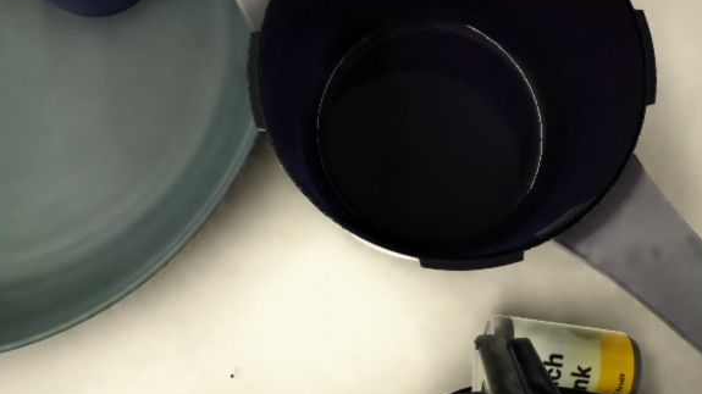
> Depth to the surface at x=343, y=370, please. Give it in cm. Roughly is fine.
About 26 cm.
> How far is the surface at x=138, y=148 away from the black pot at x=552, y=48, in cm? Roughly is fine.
About 17 cm.
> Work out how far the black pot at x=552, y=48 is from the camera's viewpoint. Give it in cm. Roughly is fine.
About 24 cm.
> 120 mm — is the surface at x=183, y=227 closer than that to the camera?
No.
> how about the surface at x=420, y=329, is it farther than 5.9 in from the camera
Yes.
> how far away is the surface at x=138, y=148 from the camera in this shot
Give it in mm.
About 264 mm.
